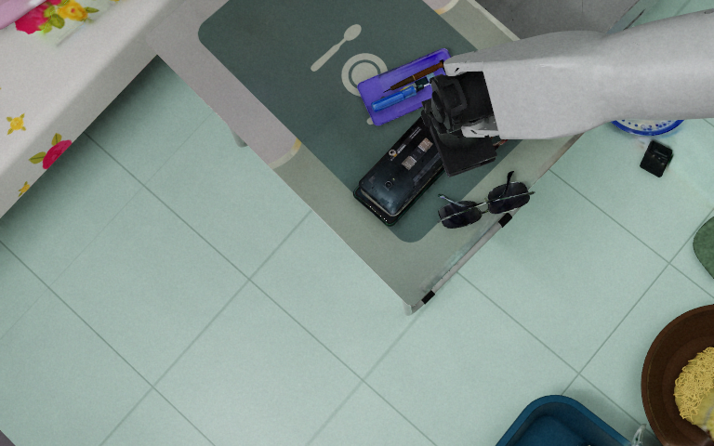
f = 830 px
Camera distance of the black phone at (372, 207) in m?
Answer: About 1.20 metres from the camera.
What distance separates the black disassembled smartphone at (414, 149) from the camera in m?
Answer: 1.19 metres or so.
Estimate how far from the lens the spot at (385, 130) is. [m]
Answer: Close to 1.24 metres.
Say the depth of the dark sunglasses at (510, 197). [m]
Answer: Somewhere near 1.18 metres.
